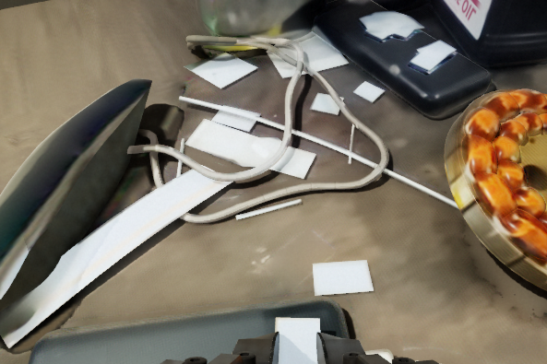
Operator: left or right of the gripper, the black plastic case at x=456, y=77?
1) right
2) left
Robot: 1) right
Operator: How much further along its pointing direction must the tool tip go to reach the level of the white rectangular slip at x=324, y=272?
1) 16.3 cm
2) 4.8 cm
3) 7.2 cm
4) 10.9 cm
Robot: 2) 4.8 cm
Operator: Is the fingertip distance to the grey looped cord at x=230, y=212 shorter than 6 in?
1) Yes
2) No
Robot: 1) Yes
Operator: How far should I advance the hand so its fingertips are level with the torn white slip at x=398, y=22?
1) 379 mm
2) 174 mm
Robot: 2) 174 mm
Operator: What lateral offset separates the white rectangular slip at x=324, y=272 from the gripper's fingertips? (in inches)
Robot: Right 0.6 in
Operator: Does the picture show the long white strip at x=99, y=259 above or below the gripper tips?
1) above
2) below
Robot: 1) above
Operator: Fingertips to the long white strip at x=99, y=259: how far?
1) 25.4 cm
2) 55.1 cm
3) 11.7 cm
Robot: 3) 11.7 cm
